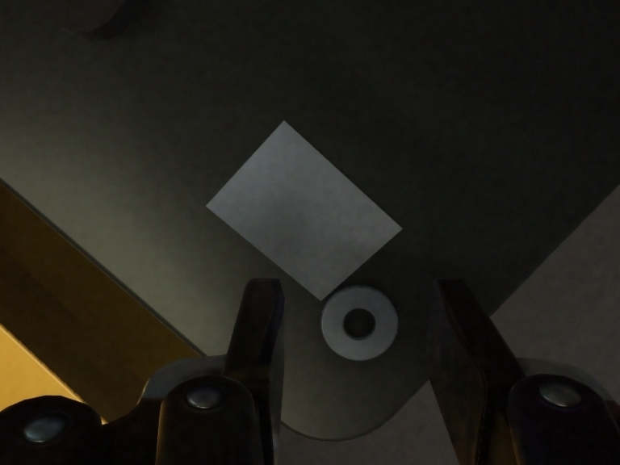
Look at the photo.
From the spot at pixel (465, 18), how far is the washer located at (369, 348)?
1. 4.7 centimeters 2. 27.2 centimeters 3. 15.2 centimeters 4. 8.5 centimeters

4.

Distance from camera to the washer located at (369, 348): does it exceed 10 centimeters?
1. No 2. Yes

2.

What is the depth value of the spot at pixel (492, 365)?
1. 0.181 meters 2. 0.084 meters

2.

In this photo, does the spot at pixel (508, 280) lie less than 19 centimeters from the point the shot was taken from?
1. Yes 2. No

1.

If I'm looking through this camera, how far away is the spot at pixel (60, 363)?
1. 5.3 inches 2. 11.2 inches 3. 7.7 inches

3.

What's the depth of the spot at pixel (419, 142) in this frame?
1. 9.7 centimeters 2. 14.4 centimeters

2.

